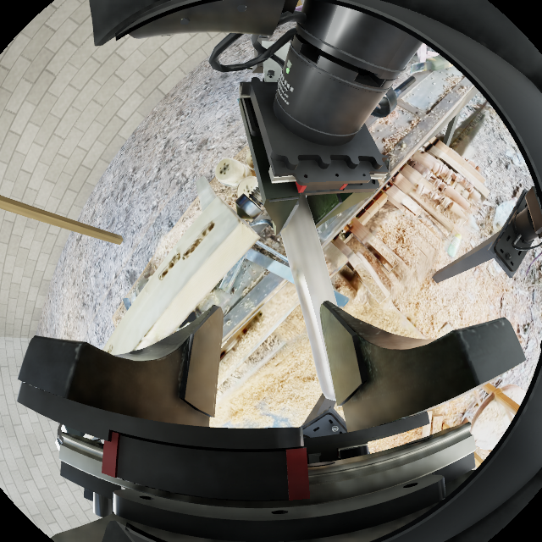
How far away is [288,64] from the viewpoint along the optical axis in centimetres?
8.7

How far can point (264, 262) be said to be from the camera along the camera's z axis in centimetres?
51.4

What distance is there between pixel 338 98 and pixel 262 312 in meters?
0.513

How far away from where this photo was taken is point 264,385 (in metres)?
1.172

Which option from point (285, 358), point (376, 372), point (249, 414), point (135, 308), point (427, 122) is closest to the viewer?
point (376, 372)

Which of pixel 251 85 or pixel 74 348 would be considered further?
pixel 251 85

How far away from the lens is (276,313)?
0.544 metres

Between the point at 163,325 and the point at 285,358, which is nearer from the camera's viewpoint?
the point at 163,325

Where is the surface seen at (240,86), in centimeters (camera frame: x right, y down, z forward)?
(-2.2, -13.1, 13.4)

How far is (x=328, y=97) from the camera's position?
0.295ft

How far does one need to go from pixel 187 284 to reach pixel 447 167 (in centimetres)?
115.1

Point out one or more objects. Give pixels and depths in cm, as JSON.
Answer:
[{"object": "mortised wooden post", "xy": [196, 254], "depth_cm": 34.3}]

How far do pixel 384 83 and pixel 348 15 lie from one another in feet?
0.128

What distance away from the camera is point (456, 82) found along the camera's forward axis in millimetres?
381

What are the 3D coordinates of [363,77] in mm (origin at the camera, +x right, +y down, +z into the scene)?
(43, -90, 79)

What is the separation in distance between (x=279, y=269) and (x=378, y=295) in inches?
21.05

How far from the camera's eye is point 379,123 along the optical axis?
1.518 ft

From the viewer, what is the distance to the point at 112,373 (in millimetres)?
42
